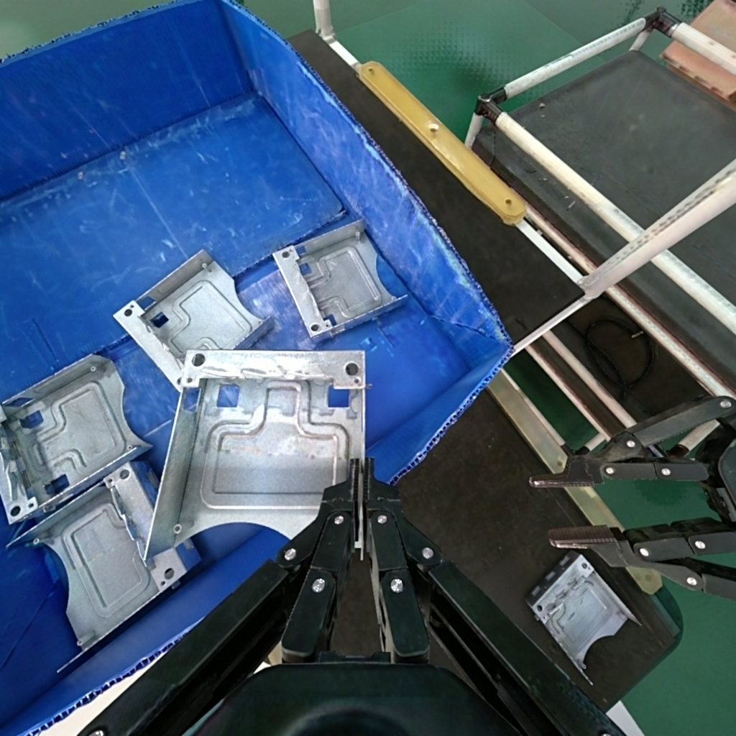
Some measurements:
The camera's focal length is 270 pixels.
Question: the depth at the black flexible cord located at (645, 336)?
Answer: Roughly 95.6 cm.

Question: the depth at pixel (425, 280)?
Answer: Roughly 29.0 cm.

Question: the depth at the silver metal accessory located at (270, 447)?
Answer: Roughly 17.4 cm.

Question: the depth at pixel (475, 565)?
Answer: Roughly 43.4 cm.

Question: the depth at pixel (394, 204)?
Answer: Roughly 27.4 cm.

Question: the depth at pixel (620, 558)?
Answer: Roughly 17.4 cm.

